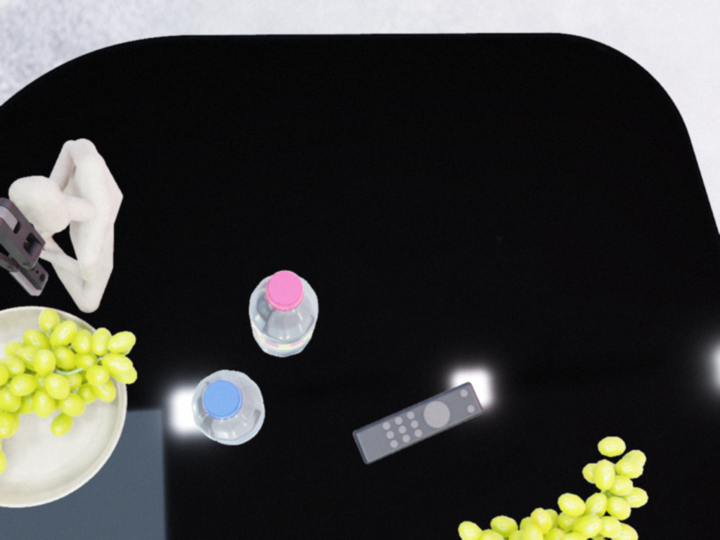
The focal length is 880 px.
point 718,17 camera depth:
1.5 m.
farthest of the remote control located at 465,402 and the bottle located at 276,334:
The remote control.
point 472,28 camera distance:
1.5 m.
